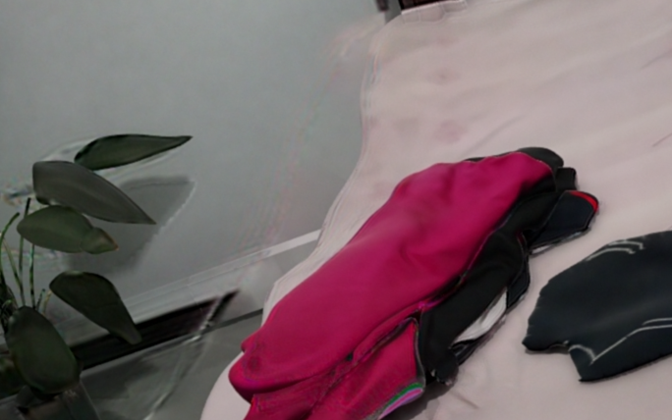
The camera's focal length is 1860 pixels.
Between pixel x=44, y=305 and pixel x=519, y=250, the one that lies farther from the camera is pixel x=44, y=305.
From the lens, pixel x=256, y=368 is about 2.2 metres away.
Between pixel x=519, y=250 and the dark folded garment near x=639, y=280, the distance is 0.2 metres.
The depth at pixel x=377, y=365 is 2.2 metres.
The picture puts the dark folded garment near x=639, y=280 at a depth of 2.2 metres.
Pixel x=363, y=68 sits 3.7 metres from the camera.
Seen from the camera, of pixel x=336, y=39 and pixel x=515, y=214 the further one is pixel x=336, y=39.
